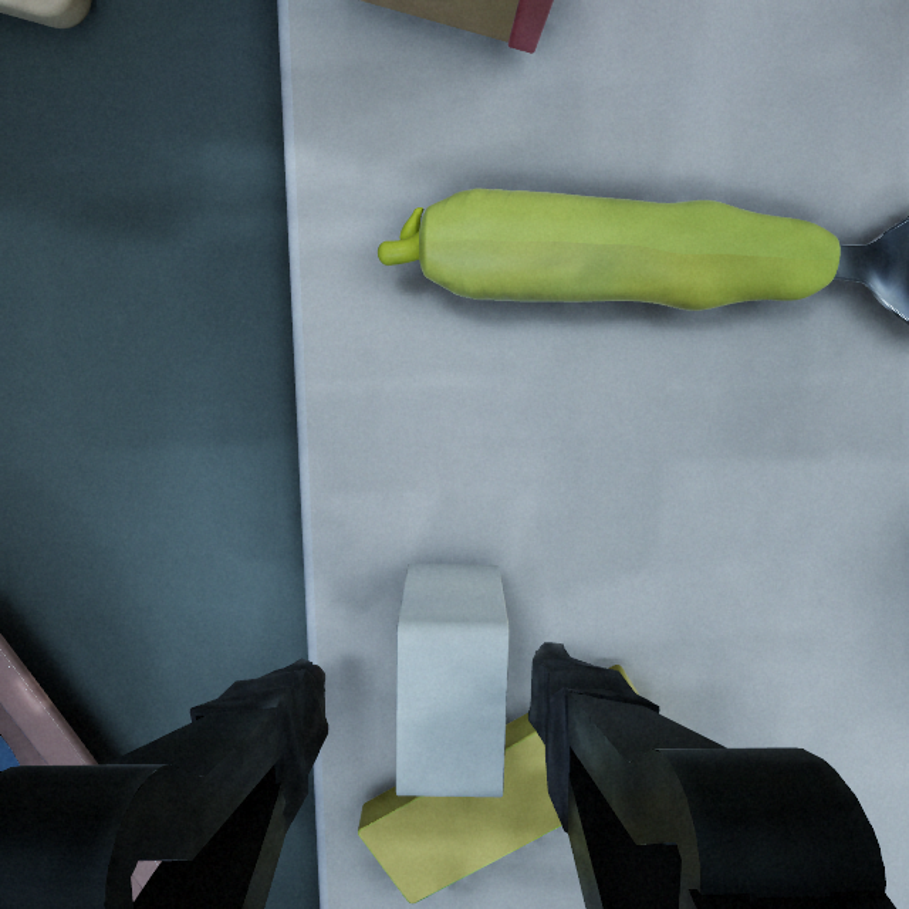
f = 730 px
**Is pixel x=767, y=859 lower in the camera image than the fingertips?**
Yes.

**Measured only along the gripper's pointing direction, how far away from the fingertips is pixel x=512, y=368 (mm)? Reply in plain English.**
Approximately 20 mm.

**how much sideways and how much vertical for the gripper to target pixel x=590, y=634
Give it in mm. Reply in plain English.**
37 mm right and 1 mm up, roughly.

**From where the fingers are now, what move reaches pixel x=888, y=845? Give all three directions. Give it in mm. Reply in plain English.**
Move 116 mm right, 57 mm down and 25 mm forward.

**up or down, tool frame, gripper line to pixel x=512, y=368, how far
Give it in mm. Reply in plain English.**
Approximately 64 mm up.

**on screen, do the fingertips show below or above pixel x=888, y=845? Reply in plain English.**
In the picture, the fingertips are above pixel x=888, y=845.

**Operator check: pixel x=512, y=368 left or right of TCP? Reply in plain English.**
Right for pixel x=512, y=368.

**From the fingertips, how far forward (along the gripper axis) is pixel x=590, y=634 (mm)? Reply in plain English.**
23 mm.

